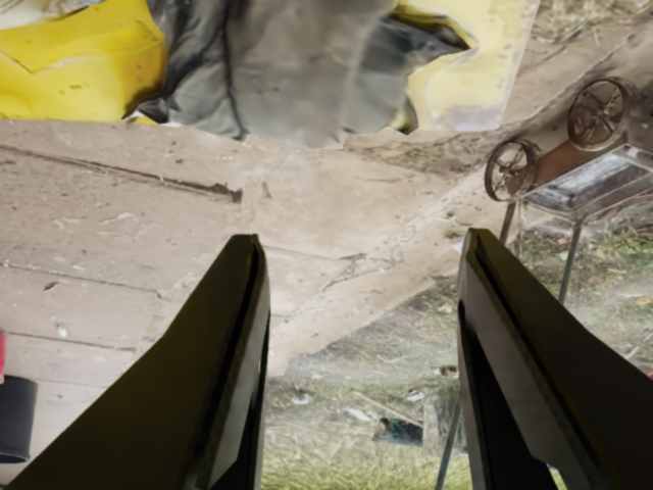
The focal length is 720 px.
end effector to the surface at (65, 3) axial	0.23m.
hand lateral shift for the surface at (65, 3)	Left 0.13m.
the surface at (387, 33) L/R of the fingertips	Right.
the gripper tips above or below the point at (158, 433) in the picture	Above.
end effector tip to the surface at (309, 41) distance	0.26m.
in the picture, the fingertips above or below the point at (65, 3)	Below.
